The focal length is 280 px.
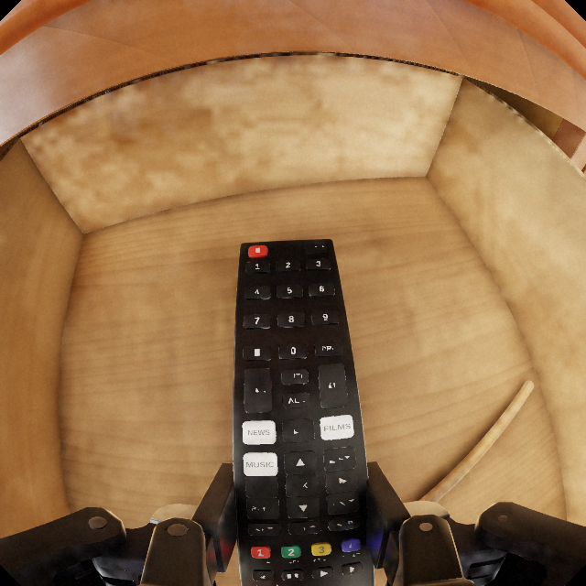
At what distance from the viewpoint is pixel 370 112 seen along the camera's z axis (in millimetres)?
163

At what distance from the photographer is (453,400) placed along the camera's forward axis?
13.2cm

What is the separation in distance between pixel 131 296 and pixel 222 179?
0.107 m

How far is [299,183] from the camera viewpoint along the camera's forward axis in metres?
0.212

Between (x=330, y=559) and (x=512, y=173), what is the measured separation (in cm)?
22.4

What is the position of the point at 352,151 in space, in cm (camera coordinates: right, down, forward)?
(4.7, -11.1, 19.3)

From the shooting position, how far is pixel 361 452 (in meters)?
0.075

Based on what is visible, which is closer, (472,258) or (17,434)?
(17,434)

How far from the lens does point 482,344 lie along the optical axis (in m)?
0.148

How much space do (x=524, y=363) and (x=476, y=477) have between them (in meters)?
0.086

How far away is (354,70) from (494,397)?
22.4 cm

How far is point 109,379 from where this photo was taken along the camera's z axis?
0.441 feet

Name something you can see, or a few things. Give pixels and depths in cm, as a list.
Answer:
- wooden spoon [461, 467]: 10.6 cm
- black remote control [316, 493]: 6.8 cm

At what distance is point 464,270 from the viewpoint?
17.6 cm

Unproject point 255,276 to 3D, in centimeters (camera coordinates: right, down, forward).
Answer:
(-1.5, -0.7, 10.9)

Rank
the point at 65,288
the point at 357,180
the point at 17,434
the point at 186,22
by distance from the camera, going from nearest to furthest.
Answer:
the point at 186,22 < the point at 17,434 < the point at 65,288 < the point at 357,180

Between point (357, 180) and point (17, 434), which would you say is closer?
point (17, 434)

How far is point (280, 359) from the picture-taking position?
0.300 feet
